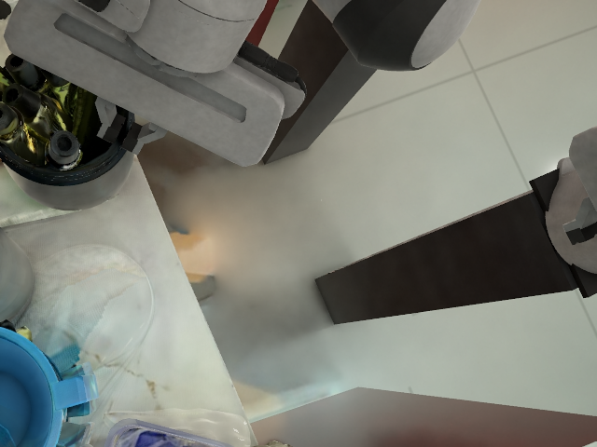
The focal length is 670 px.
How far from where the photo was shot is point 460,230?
1.09 metres

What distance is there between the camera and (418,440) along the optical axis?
3.427 feet

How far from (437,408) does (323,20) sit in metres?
0.76

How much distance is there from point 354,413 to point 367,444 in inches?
12.93

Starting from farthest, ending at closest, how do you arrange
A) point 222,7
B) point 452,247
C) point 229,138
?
1. point 452,247
2. point 229,138
3. point 222,7

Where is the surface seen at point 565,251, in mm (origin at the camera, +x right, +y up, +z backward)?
(349, -37, -876)

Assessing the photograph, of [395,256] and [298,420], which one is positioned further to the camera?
[298,420]

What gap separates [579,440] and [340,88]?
0.88 meters

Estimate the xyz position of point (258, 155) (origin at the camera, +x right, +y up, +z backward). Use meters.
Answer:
(-0.030, 0.052, -0.515)

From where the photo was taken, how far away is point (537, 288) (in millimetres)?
955

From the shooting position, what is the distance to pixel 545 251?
0.91 meters

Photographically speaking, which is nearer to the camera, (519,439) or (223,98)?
(223,98)

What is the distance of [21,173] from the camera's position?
53.1 cm

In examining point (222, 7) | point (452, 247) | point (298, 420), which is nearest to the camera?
point (222, 7)

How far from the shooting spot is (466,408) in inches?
46.19

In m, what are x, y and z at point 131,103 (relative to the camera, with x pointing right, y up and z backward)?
(-0.122, 0.087, -0.490)

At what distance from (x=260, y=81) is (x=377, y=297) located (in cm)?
110.3

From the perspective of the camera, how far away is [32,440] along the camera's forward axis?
1.682ft

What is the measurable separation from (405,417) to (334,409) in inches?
13.81

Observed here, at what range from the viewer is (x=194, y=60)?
43.2cm

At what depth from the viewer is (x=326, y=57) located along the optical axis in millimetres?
1300

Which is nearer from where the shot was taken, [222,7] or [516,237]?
[222,7]

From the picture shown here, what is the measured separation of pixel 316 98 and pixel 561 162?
2.149 ft
